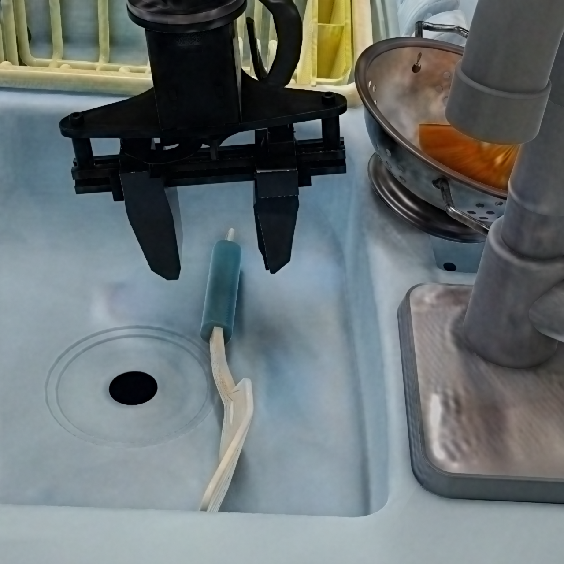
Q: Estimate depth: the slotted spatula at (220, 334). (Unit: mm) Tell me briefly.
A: Around 422 mm.
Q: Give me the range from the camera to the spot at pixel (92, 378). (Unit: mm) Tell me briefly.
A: 431 mm or so.
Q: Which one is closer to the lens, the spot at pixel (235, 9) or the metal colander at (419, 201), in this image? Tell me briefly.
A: Going with the spot at pixel (235, 9).
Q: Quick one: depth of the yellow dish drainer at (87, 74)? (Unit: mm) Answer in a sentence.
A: That's 465 mm.
